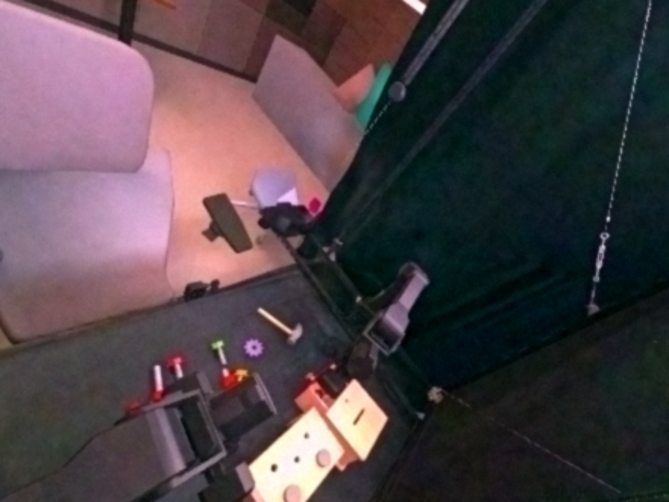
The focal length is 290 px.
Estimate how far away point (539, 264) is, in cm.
87.8
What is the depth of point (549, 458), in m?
0.523
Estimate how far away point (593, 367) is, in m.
0.663
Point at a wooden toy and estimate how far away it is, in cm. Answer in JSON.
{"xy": [308, 437], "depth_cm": 65.6}
